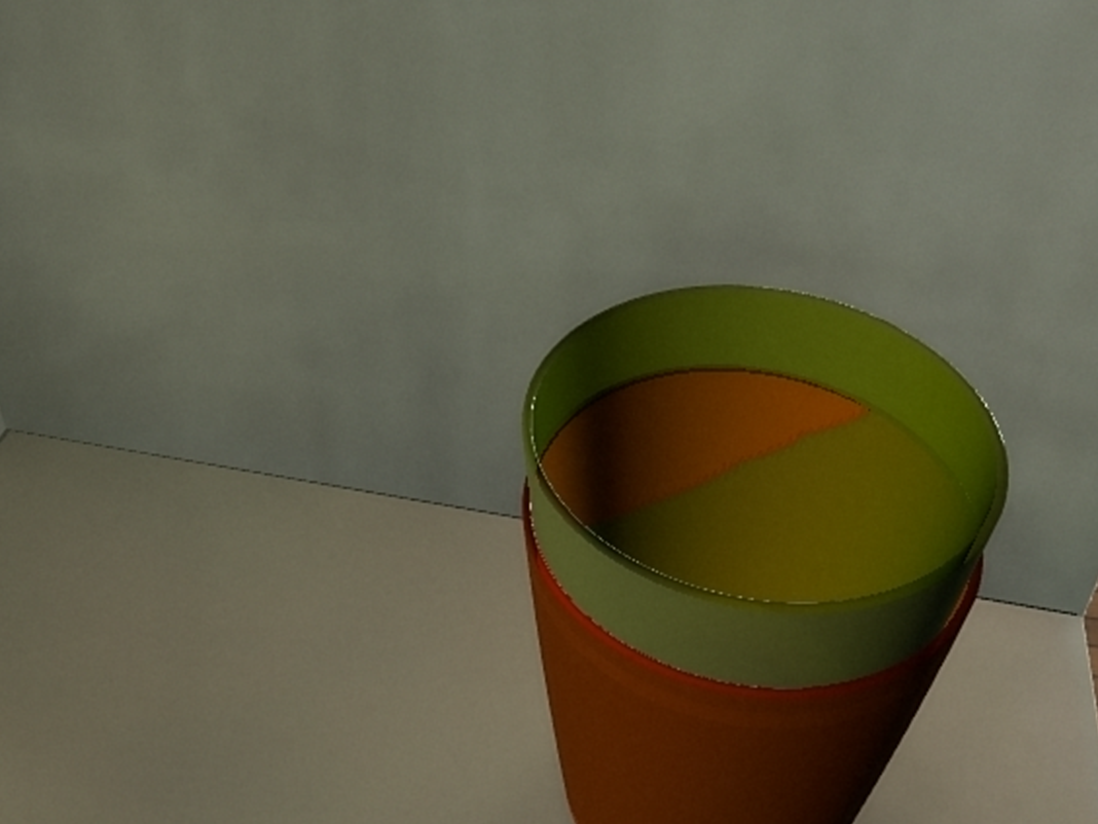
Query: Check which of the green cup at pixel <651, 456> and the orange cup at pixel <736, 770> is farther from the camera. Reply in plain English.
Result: Looks like the green cup.
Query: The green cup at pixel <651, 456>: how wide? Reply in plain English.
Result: roughly 2.9 in
